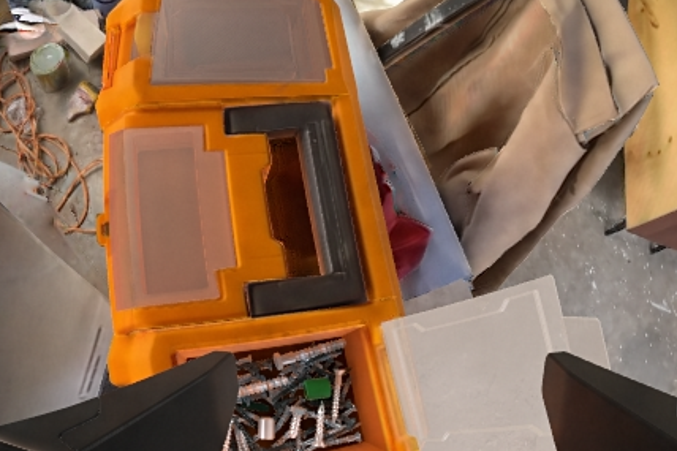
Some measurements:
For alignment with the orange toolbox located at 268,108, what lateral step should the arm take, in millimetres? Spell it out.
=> left ninety-two millimetres
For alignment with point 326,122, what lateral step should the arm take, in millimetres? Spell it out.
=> left fifty millimetres
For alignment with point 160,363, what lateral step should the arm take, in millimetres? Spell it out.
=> left one hundred forty millimetres
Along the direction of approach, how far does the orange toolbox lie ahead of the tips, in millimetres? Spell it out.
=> two hundred sixty-seven millimetres
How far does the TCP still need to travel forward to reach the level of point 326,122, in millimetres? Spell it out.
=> two hundred seventy-nine millimetres
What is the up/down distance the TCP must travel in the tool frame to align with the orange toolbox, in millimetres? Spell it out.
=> up fifty-seven millimetres
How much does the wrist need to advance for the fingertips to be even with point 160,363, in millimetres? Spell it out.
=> one hundred fifty-four millimetres
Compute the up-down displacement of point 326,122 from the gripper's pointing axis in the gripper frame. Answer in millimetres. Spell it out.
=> up forty-six millimetres
